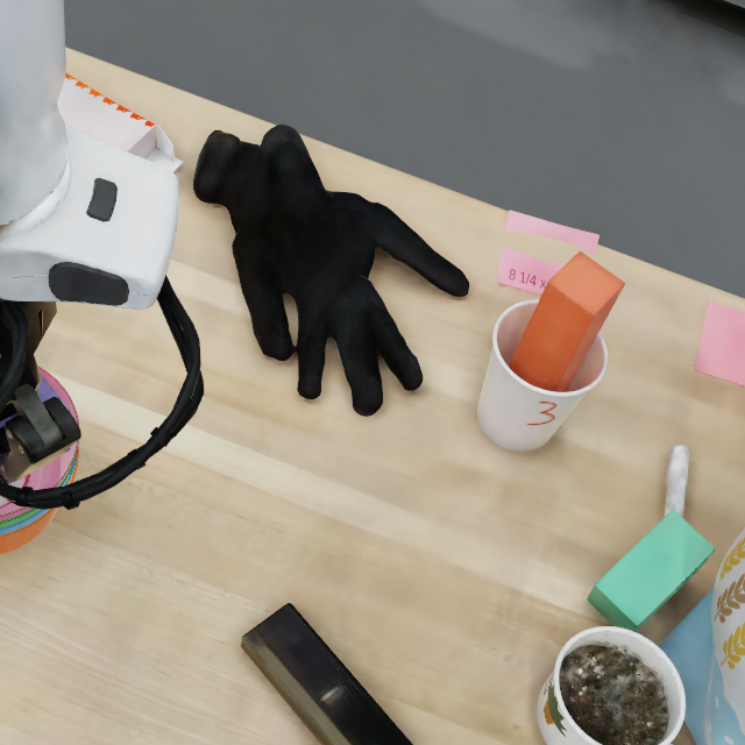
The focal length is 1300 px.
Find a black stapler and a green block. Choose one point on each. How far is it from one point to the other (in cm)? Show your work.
Black stapler: at (345, 710), depth ≈ 78.5 cm
Green block: at (646, 566), depth ≈ 84.2 cm
Difference across the image ≈ 21.1 cm
Depth difference = 84.2 - 78.5 = 5.7 cm
Distance = sqrt(difference across the image^2 + depth difference^2) = sqrt(21.1^2 + 5.7^2) = 21.9 cm
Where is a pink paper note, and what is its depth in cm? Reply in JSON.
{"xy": [725, 345], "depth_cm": 101.8}
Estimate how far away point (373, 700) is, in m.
0.792
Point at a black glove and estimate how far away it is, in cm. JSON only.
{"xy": [327, 276], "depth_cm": 96.6}
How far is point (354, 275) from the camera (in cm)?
97.0
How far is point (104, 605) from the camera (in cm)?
81.6
